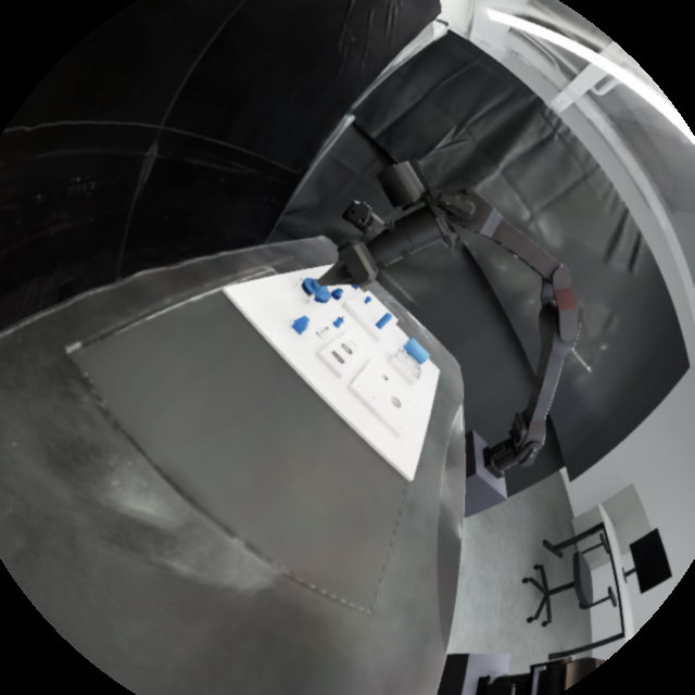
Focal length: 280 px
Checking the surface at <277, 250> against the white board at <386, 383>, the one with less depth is the white board at <386, 383>.
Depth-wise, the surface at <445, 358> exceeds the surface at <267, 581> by 24.9 inches.
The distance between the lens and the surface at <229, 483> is 8.4 inches.
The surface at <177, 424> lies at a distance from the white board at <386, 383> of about 13.0 inches.
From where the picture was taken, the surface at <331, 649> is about 5.6 inches away.
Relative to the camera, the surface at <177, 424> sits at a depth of 8.5 inches.
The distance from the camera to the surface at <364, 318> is 22.1 inches.
